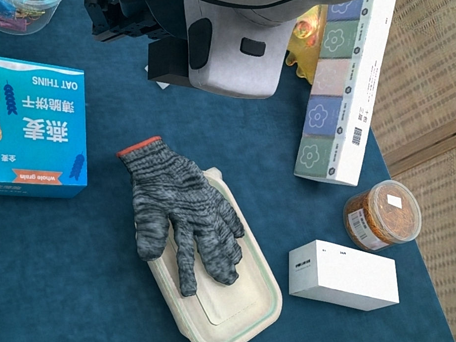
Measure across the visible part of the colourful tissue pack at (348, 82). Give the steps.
True size ≈ 8.5 cm
Opposite edges: (314, 75), (376, 88)
Apparent size = √((376 − 314)² + (88 − 75)²) = 63 px
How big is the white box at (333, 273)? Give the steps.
True size ≈ 13.9 cm
Opposite edges: (289, 264), (397, 287)
Apparent size = √((397 − 289)² + (287 − 264)²) = 110 px
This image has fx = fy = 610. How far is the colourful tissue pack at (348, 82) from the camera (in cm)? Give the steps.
Depth = focal length × true size / apparent size = 610 × 8.5 / 63 = 82.3 cm
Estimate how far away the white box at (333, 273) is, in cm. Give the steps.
Depth = focal length × true size / apparent size = 610 × 13.9 / 110 = 77.1 cm
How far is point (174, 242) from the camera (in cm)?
63.5
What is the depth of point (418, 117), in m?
1.490
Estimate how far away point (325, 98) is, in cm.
81.8
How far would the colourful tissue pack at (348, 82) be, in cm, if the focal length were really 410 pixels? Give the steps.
Depth = focal length × true size / apparent size = 410 × 8.5 / 63 = 55.3 cm
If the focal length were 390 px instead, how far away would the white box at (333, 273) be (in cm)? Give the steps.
Depth = focal length × true size / apparent size = 390 × 13.9 / 110 = 49.3 cm
